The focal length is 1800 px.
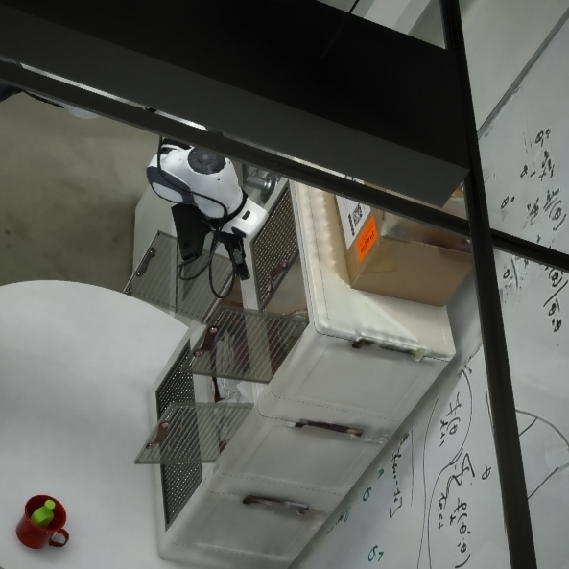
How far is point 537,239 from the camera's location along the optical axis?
3388 millimetres

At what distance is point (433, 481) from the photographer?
137.85 inches

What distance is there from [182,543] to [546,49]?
1.30 metres

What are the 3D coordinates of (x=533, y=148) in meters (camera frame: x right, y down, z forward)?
(0.488, -0.267, 3.523)

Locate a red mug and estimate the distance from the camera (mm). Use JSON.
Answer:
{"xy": [27, 533], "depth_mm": 3756}

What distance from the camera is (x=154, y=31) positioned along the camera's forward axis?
5.502 feet

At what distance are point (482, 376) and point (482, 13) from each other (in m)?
0.96

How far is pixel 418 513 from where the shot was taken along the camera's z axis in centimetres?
351.9

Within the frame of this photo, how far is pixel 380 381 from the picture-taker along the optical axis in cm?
353.5

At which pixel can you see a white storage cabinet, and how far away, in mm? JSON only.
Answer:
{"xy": [226, 506], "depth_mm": 3797}

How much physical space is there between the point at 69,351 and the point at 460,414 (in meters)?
1.11

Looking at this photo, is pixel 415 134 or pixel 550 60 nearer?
pixel 415 134

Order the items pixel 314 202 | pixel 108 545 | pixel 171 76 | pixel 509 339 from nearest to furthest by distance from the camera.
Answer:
pixel 171 76 → pixel 509 339 → pixel 314 202 → pixel 108 545

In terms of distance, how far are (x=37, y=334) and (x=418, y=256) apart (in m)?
1.13

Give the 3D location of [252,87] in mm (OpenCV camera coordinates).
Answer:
(-30, -185, 1688)

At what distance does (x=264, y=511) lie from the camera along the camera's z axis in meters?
3.83

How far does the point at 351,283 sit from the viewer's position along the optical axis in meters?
3.49

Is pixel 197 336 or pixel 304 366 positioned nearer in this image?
pixel 304 366

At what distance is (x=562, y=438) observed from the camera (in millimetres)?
3080
